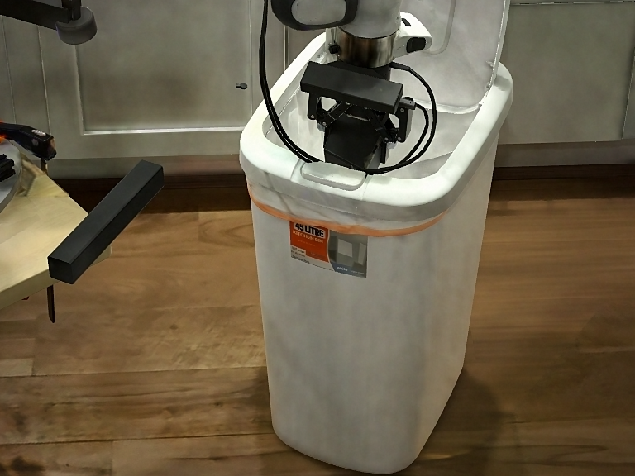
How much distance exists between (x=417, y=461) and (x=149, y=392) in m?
0.454

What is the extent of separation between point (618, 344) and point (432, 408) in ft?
1.336

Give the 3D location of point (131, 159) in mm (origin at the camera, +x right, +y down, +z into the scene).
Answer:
(-344, -144, 3124)

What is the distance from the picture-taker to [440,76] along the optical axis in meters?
2.455

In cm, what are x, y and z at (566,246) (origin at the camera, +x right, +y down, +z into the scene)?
(44.7, 1.6, 303.4)

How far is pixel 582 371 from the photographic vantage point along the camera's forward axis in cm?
279.2

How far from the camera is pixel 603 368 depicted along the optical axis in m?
2.797

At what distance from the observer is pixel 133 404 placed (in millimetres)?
2729

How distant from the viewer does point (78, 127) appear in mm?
2962

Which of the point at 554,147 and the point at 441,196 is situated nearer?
the point at 441,196

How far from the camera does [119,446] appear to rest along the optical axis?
265.9 cm

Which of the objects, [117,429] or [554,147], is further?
[554,147]

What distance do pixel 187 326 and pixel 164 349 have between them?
68 mm

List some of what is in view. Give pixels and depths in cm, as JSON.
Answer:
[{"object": "white trash bin", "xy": [368, 301], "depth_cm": 236.2}]

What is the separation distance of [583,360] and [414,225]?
0.680 m

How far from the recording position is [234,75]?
2923 mm

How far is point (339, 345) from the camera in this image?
7.999 ft

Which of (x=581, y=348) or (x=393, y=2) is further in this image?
(x=581, y=348)
